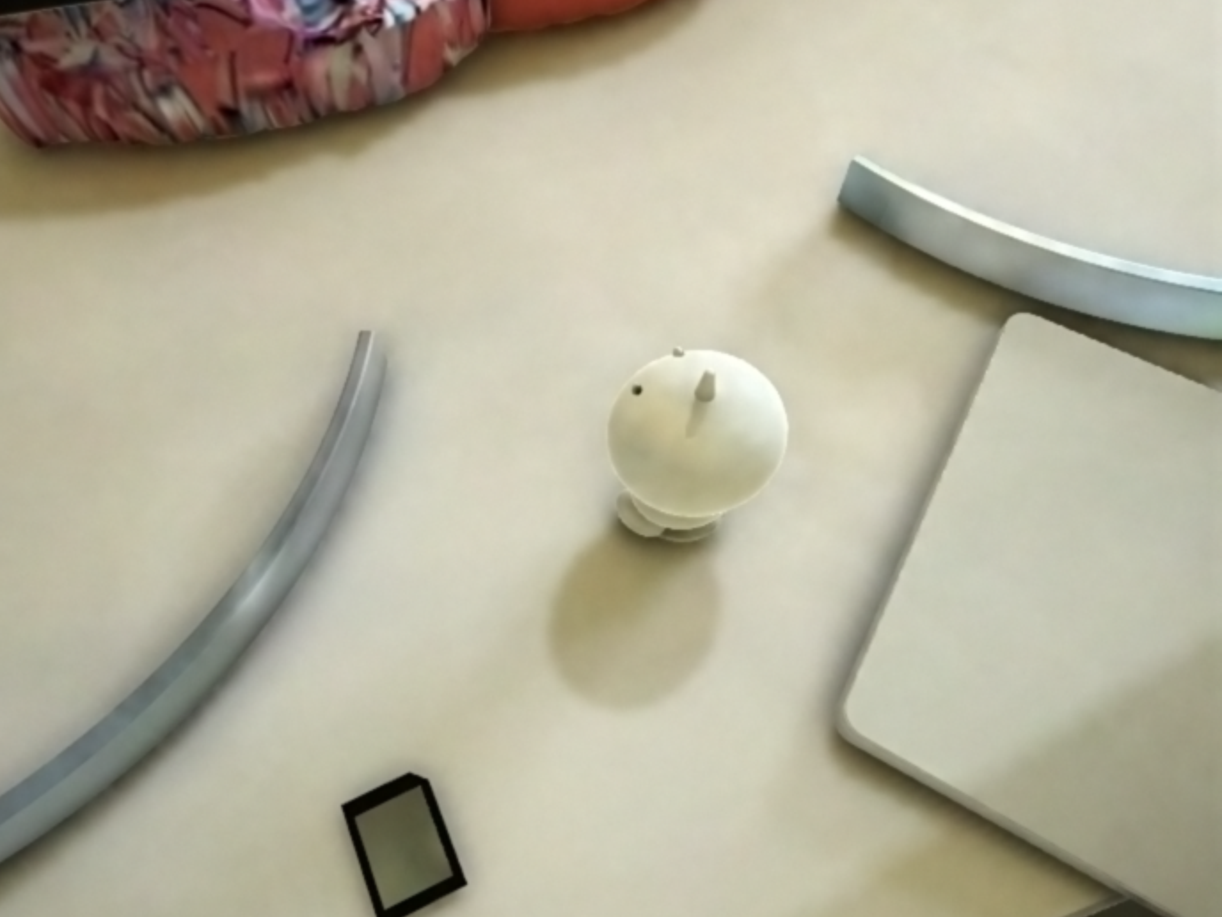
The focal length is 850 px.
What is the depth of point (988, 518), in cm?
25.2
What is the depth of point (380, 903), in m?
0.219
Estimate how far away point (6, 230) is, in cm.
34.1
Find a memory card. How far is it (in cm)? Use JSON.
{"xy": [420, 843], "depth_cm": 22.5}
